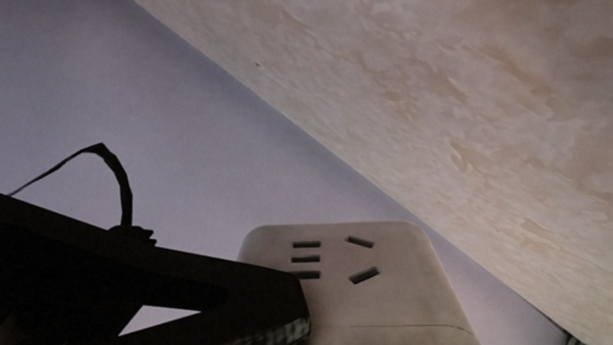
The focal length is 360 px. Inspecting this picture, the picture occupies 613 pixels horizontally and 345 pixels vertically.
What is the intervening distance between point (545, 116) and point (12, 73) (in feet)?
2.054

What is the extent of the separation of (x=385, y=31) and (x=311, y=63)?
11.1cm

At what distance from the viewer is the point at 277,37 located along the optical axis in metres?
0.355

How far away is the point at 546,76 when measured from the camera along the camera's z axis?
214mm

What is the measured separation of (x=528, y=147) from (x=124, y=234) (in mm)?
280

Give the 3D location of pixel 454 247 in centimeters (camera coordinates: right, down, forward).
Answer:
(25.4, 12.8, 61.4)

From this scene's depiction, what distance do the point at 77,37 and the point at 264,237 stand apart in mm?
567

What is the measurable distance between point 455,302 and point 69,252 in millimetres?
82

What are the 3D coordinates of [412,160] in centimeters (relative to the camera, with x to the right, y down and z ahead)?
(12.0, -1.3, 40.6)

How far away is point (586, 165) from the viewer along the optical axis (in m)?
0.255

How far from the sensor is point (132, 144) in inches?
20.28

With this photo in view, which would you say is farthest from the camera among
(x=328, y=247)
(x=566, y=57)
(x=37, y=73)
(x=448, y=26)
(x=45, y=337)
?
(x=37, y=73)

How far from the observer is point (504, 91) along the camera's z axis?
24.3cm

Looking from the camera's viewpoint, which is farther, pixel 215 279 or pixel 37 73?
pixel 37 73

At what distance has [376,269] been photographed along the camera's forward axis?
0.282ft

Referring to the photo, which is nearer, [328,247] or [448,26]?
[328,247]

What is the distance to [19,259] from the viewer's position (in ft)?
0.250

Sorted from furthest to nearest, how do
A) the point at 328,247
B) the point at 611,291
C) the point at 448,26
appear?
the point at 611,291 > the point at 448,26 > the point at 328,247

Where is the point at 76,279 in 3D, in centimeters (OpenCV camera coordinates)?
(-4.9, 2.3, 7.6)

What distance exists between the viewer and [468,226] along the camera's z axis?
18.33 inches

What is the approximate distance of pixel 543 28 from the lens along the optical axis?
191mm

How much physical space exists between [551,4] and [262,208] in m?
0.436

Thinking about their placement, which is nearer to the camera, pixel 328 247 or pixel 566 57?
pixel 328 247
